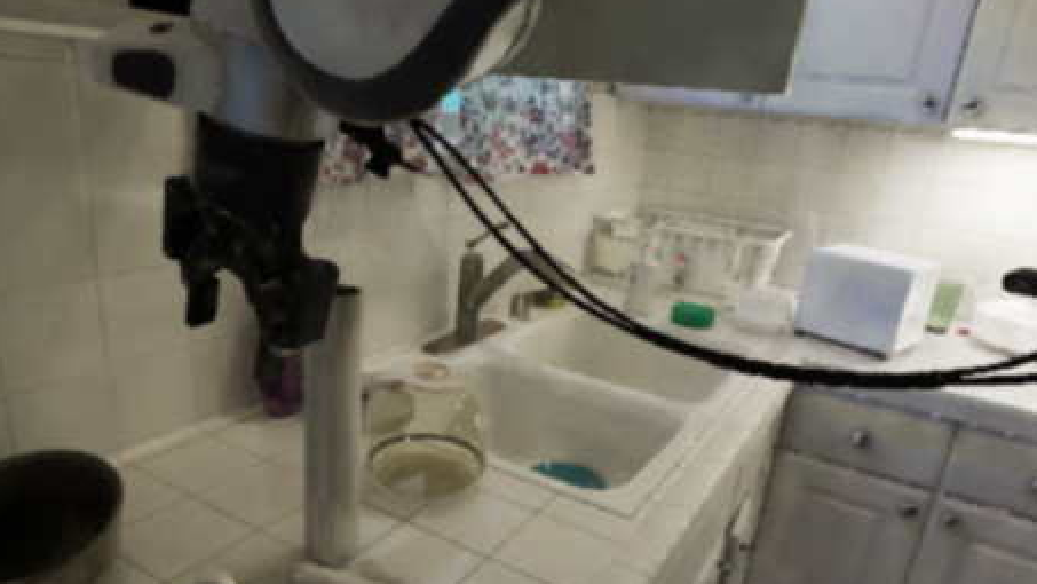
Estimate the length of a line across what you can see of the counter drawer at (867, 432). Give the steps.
Physical size ≈ 15.1 cm
Opposite edges: (858, 469), (875, 401)
Apparent size = √((875 - 858)² + (469 - 401)²) = 70 px
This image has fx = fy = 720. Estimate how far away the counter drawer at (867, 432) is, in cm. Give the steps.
Distance = focal length · physical size / apparent size = 720 · 15.1 / 70 = 155.3 cm
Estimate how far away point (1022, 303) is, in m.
1.66
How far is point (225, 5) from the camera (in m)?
0.36
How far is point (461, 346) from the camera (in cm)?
137.4
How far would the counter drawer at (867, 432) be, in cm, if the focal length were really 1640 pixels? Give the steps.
Distance = focal length · physical size / apparent size = 1640 · 15.1 / 70 = 353.8 cm
